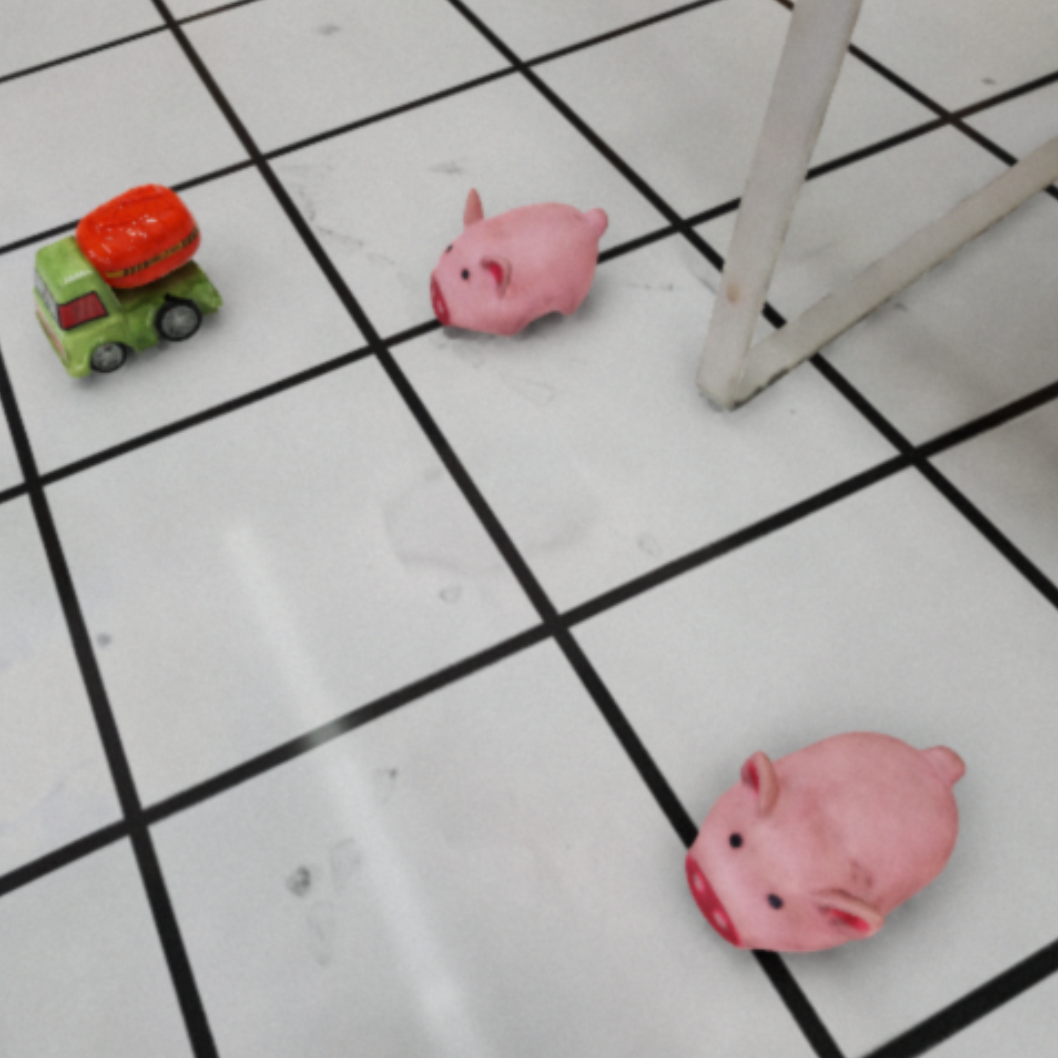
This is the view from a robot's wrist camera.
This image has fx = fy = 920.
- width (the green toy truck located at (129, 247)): 50 mm
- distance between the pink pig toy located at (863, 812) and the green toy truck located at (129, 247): 211 mm
